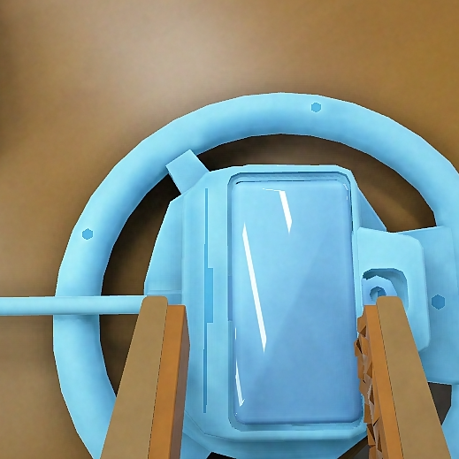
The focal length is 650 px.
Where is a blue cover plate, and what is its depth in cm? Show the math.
Location: (295, 363)
Endpoints: (285, 181), (298, 423)
Size in the image = √((298 - 285)² + (423 - 181)²) = 242 px
True size ≈ 4.8 cm
Depth = focal length · true size / size in the image = 650 · 4.8 / 242 = 12.9 cm
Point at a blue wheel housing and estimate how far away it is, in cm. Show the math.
Location: (440, 309)
Endpoints: (208, 105), (208, 456)
Size in the image = 456 - 105 = 351 px
True size ≈ 7.9 cm
Depth = focal length · true size / size in the image = 650 · 7.9 / 351 = 14.6 cm
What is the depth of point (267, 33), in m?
0.18
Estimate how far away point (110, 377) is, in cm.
15.5
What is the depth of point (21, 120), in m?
0.17
